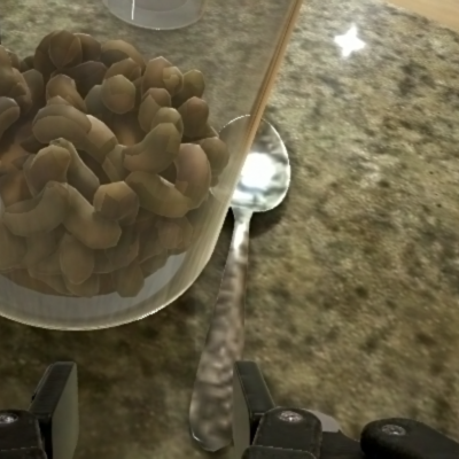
Is pixel (188, 418) positioned to the left or right of the gripper in this frame? right
How much should the hand move in the plane perpendicular to the gripper's axis to point right at pixel (452, 250), in mm? right: 132 millimetres, up: 20 millimetres
How far is it, along the gripper's heading, from the fingertips to pixel (452, 250), in mm? approximately 118 millimetres
How far is pixel (188, 418) displaced vertically from the end effector's aim, in the end effector frame, in mm? down: 25 millimetres
Report the distance pixel (188, 418) lies ahead of the fingertips along the gripper's heading. Answer in mm. approximately 40 millimetres
